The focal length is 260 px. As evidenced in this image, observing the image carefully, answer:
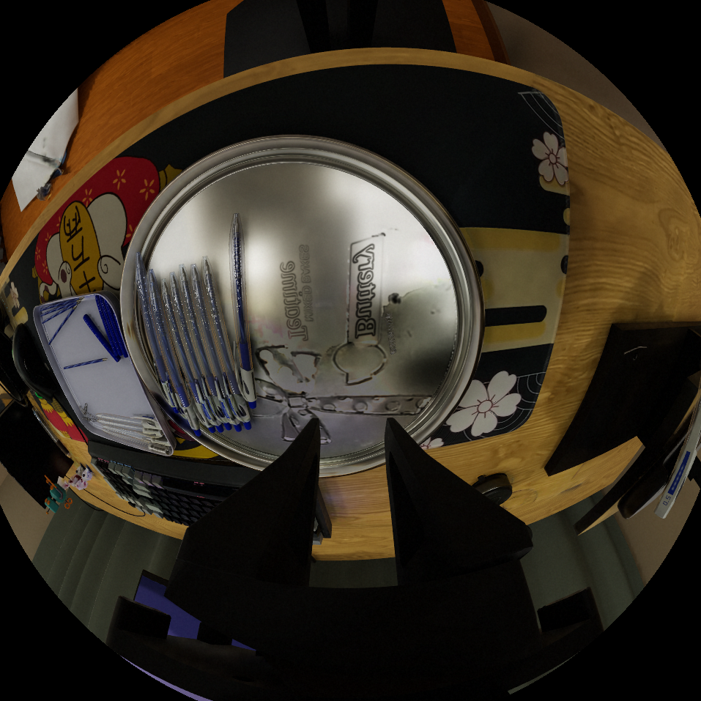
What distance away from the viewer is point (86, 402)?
20.2 centimetres

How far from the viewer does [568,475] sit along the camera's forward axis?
29.8 centimetres

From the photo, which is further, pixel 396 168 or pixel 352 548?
pixel 352 548

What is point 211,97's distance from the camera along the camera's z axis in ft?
0.29

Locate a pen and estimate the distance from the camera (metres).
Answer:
(240,336), 0.152 metres

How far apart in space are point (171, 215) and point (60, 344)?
232mm

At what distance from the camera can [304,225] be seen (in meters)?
0.13

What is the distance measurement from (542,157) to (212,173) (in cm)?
20.3

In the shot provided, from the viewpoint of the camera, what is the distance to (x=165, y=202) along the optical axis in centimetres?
11.2

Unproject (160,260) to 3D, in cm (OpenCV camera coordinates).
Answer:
(-12.6, -6.0, 13.4)

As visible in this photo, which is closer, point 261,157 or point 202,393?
point 261,157

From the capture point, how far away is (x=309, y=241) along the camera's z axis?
0.14 m

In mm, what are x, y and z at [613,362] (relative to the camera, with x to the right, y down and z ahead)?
(259, 11, 164)

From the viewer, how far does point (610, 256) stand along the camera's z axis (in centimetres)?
13.1

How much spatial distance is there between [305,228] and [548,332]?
192 mm

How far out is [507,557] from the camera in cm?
3.4

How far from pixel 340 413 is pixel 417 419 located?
61 mm

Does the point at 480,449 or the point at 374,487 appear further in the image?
the point at 374,487
